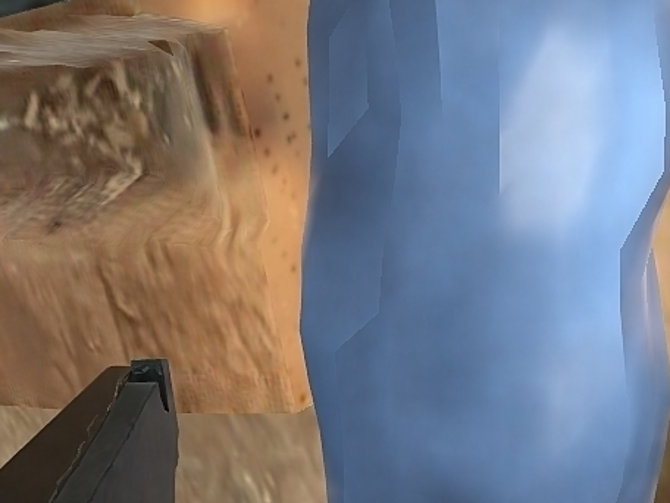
The gripper tips — how far from the spot at pixel <68, 236>? -> 21.8cm
